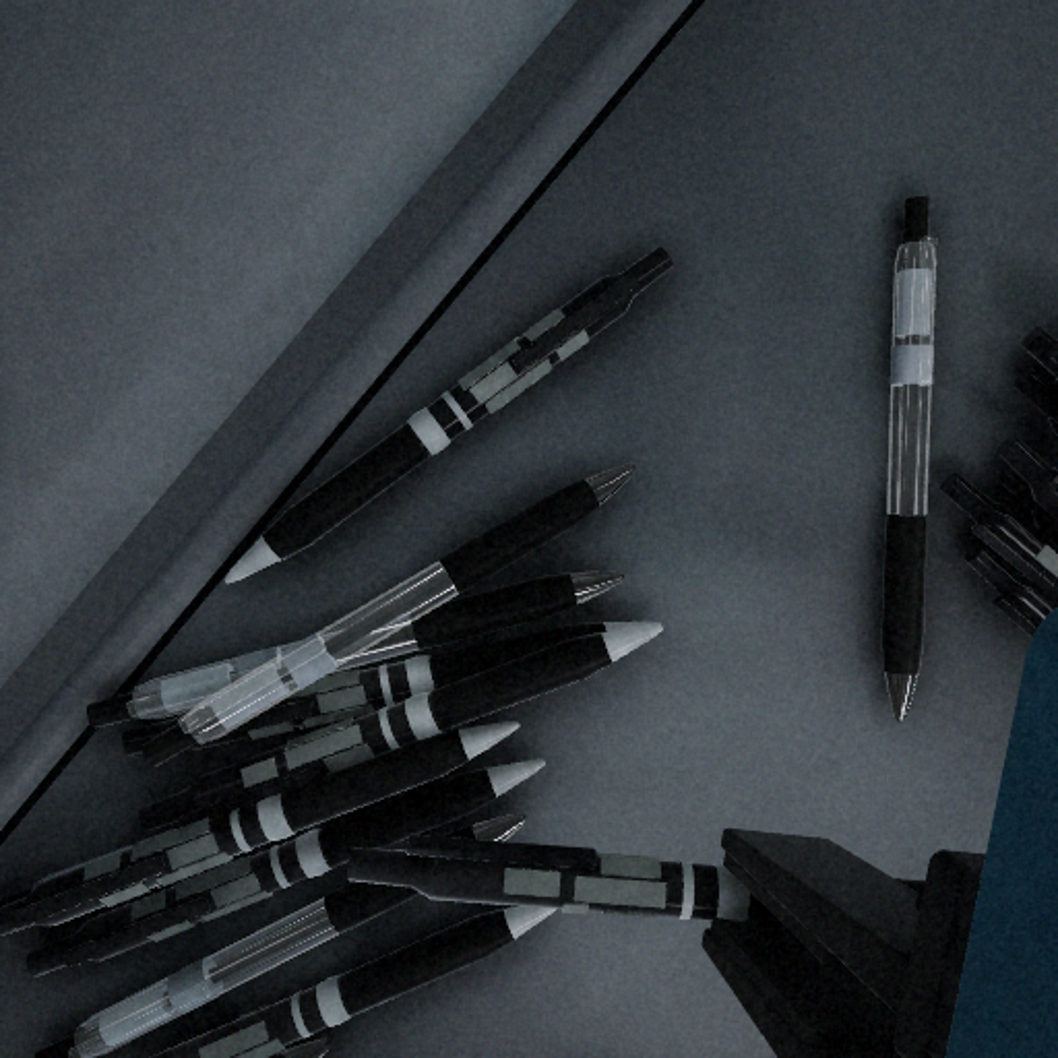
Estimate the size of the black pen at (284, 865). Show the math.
True size ≈ 14.2 cm
Edges: (27, 968), (545, 761)
Size in the image = √((545 - 27)² + (968 - 761)²) = 558 px
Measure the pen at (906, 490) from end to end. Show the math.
True size ≈ 14.1 cm
Edges: (899, 723), (917, 196)
Size in the image = √((917 - 899)² + (723 - 196)²) = 527 px
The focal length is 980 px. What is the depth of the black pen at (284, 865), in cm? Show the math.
Depth = focal length · true size / size in the image = 980 · 14.2 / 558 = 24.9 cm
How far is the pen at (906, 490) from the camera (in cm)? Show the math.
Depth = focal length · true size / size in the image = 980 · 14.1 / 527 = 26.2 cm
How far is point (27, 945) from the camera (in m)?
0.26
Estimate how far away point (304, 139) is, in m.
0.16
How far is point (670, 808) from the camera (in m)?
0.27
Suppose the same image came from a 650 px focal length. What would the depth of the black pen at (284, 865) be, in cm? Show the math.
Depth = focal length · true size / size in the image = 650 · 14.2 / 558 = 16.5 cm
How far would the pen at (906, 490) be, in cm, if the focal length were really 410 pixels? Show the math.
Depth = focal length · true size / size in the image = 410 · 14.1 / 527 = 11.0 cm
